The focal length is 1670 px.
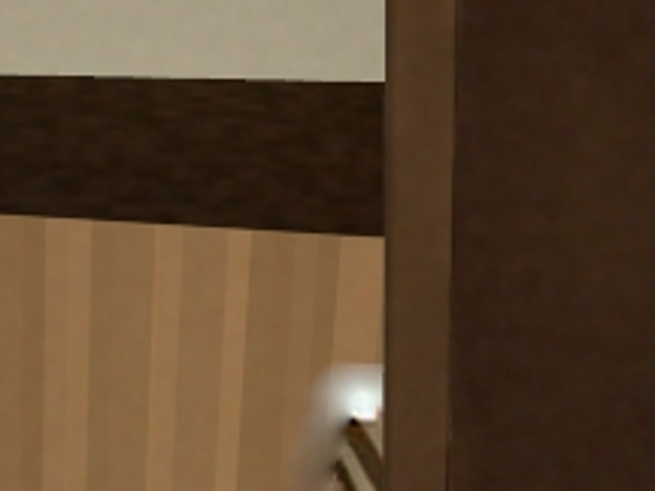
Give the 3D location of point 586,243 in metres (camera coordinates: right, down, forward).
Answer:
(0.020, 0.000, 0.125)

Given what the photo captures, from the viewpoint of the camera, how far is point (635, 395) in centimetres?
12.9

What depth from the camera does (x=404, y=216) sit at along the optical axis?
0.264ft

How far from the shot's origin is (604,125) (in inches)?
4.77

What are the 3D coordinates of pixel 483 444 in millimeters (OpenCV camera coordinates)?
(12, 16, 132)

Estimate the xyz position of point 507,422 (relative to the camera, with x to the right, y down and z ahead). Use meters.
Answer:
(0.014, 0.014, 0.131)

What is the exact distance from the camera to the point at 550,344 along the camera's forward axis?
0.13m

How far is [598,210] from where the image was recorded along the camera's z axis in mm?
124

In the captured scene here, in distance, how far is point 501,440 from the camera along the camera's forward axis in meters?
0.13

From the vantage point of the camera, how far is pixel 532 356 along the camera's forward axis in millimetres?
128

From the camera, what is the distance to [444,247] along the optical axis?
7.9cm

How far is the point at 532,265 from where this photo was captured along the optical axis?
0.13m
